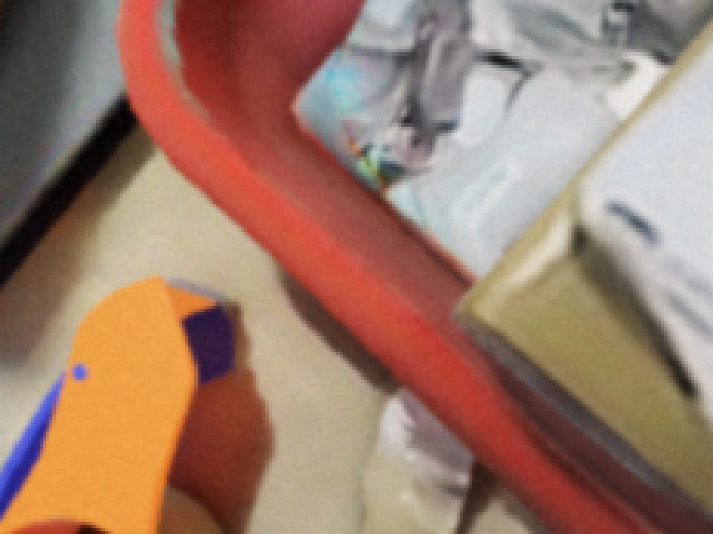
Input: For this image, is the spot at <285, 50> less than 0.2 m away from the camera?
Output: no
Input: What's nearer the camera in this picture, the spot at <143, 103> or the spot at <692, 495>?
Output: the spot at <692, 495>
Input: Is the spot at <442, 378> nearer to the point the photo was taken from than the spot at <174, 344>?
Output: yes
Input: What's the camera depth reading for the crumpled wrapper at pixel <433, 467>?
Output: ~0.228 m
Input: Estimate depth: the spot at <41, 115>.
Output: ~0.278 m
